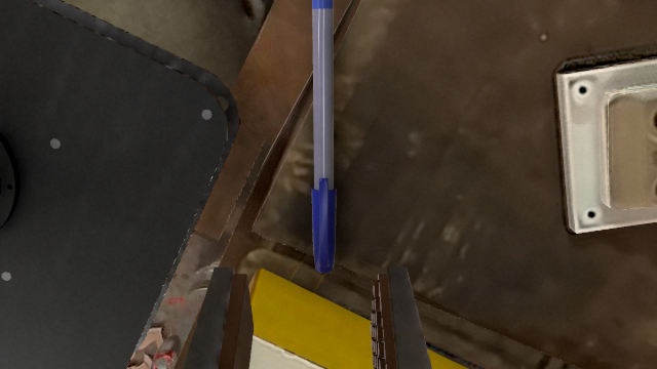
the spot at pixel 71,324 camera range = 78.6 centimetres.
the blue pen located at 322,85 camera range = 22.4 centimetres.
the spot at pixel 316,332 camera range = 23.4 centimetres.
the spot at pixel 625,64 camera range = 22.2 centimetres.
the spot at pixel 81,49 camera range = 69.0 centimetres.
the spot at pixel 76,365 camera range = 80.3 centimetres.
